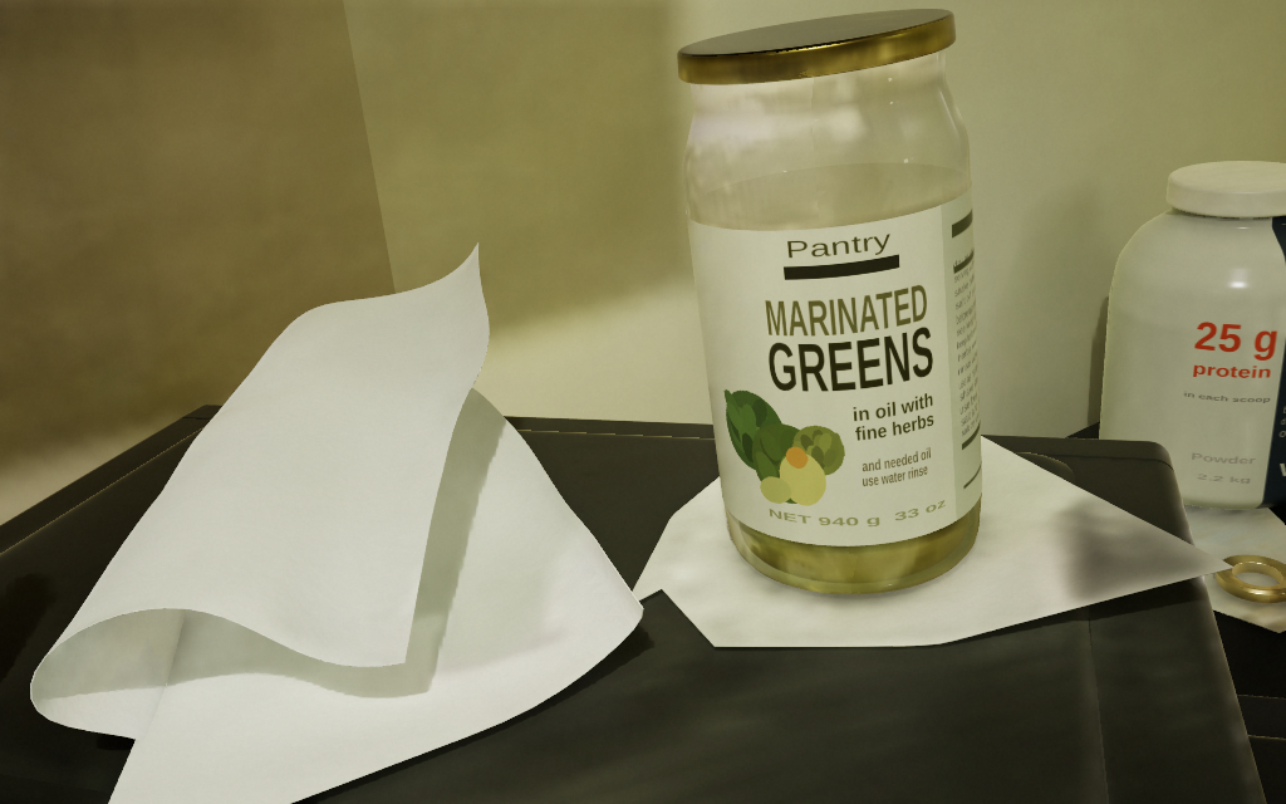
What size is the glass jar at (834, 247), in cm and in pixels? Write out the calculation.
Actual size ≈ 18.2 cm
Edges: (810, 20), (872, 593)
Size in pixels = √((872 − 810)² + (593 − 20)²) = 576 px
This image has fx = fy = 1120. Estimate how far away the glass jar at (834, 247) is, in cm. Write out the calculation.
Depth = focal length × actual size / size in pixels = 1120 × 18.2 / 576 = 35.4 cm
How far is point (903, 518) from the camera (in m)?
0.36
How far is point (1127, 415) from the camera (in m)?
1.05
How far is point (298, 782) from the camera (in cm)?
31.0
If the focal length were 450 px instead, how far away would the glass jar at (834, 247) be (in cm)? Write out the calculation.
Depth = focal length × actual size / size in pixels = 450 × 18.2 / 576 = 14.2 cm
